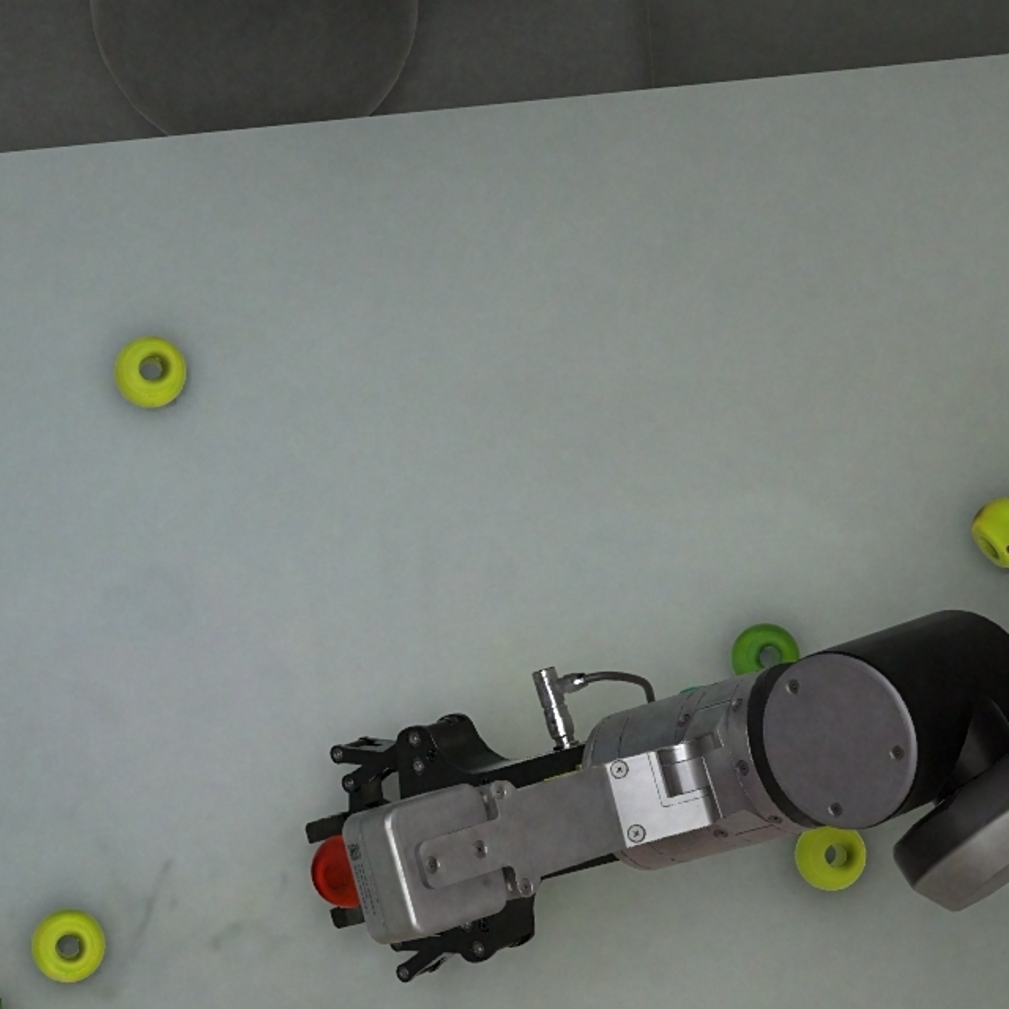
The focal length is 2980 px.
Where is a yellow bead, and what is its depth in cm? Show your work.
Position in the image: (845, 845)
Endpoints: (794, 858), (865, 858)
Size in the image = 865 - 794 = 71 px
Physical size: about 2.8 cm
Distance = focal length * physical size / size in the image = 2980 * 2.8 / 71 = 117.5 cm
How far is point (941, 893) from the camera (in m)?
0.94
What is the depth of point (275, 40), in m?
1.55
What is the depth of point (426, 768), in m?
1.09
